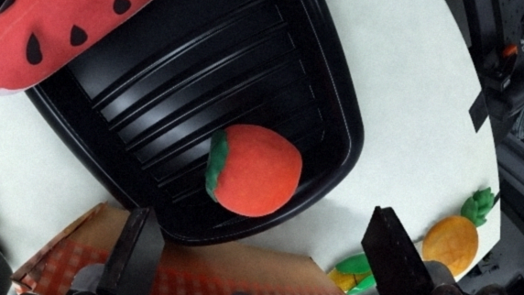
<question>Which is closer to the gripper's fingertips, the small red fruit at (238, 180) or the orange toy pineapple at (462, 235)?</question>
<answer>The nearer one: the small red fruit.</answer>
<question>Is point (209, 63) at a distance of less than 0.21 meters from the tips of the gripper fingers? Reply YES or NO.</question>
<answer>YES</answer>
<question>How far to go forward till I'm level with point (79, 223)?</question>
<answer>Point (79, 223) is 0.015 meters ahead.</answer>
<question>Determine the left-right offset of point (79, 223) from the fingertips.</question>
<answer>0.117 meters to the left, roughly.</answer>
